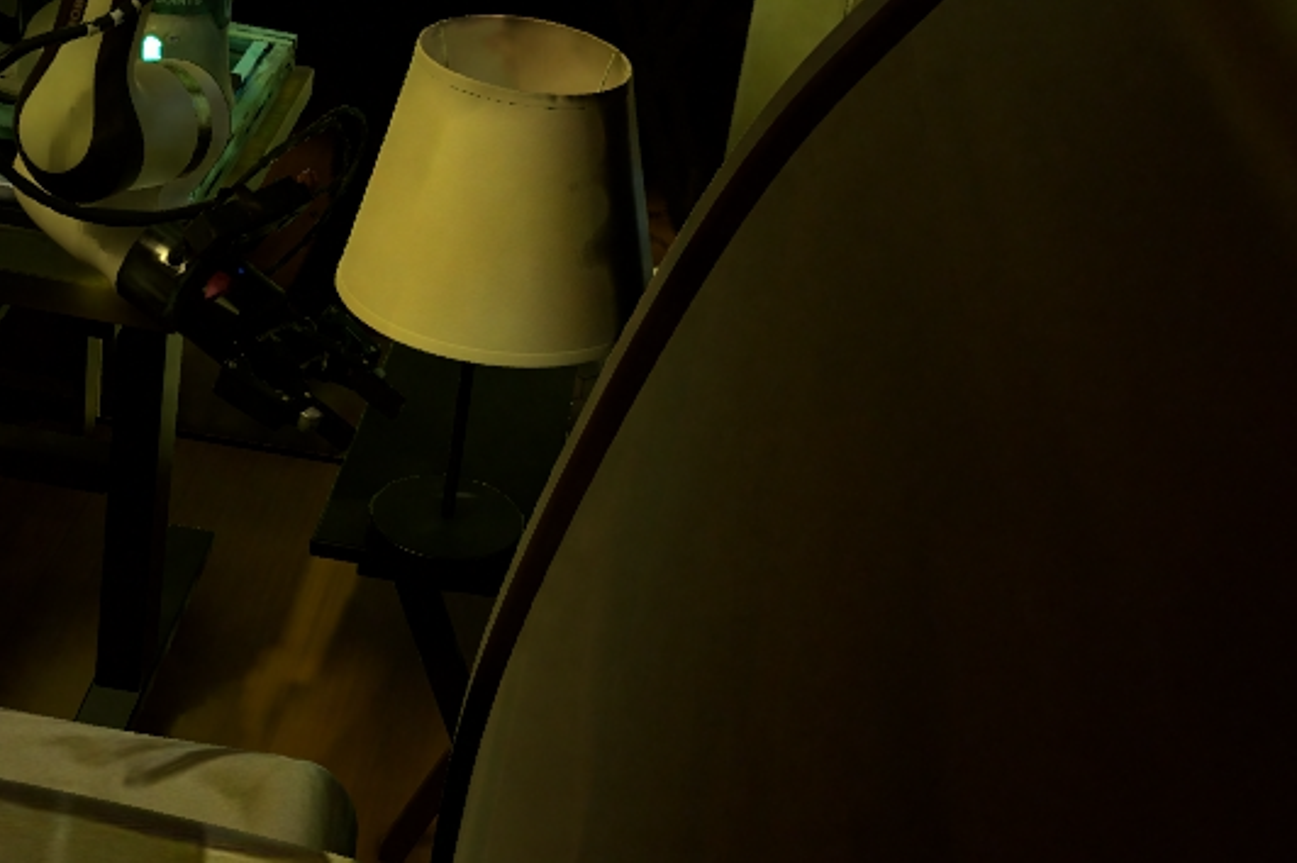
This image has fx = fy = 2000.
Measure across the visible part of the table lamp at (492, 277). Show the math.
Real span ≈ 42.1 cm
Edges: (388, 574), (580, 30)
Span in pixels = √((580 - 388)² + (574 - 30)²) = 577 px
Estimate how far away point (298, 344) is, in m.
1.528
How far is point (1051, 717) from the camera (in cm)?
56.5
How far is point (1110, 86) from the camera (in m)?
0.851
